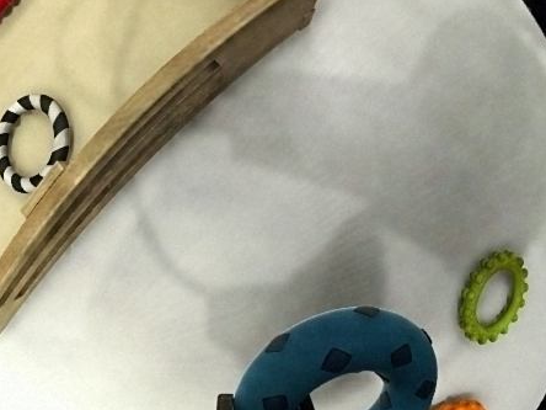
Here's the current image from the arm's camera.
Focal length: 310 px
The distance between the lens and the light green ring located at (x=470, y=293) is 7 inches.
With the spot at pixel (x=145, y=128) set to zero depth, the spot at pixel (x=536, y=35) sits at 2 inches.
The range from the camera to the spot at pixel (x=308, y=203) is 7 inches.
